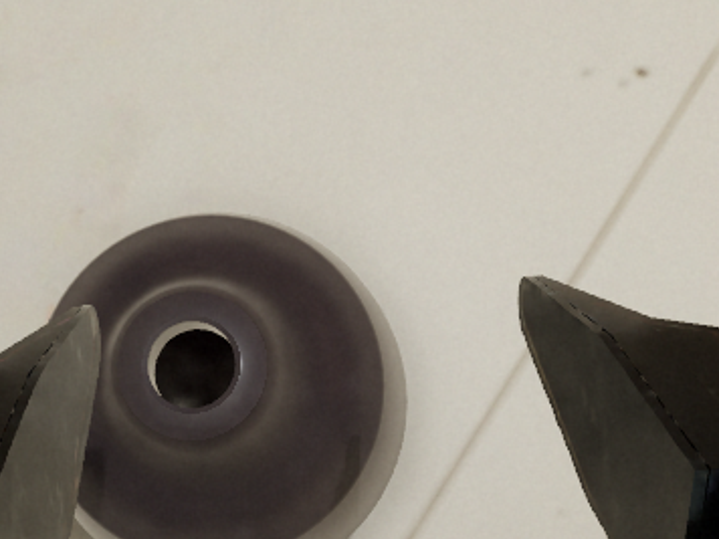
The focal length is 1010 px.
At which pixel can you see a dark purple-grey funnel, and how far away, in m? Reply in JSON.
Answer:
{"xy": [142, 499], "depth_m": 0.233}

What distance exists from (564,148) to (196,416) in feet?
0.519

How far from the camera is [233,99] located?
1.034 feet

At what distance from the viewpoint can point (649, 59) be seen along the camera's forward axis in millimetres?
325

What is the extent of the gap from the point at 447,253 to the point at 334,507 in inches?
3.68

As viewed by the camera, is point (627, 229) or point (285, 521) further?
point (627, 229)

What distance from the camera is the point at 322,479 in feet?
0.792

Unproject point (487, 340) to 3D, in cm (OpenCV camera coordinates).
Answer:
(3.8, 2.1, 30.3)

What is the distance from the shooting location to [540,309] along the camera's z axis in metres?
0.132

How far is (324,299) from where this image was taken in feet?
0.817

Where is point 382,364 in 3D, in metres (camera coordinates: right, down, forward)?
(0.006, 0.024, 0.257)

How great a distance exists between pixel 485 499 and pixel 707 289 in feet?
0.299

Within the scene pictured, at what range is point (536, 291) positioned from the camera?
13.3cm

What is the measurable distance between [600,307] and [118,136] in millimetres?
221

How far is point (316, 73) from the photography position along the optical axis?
31.8 centimetres

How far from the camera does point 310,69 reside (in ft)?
1.045
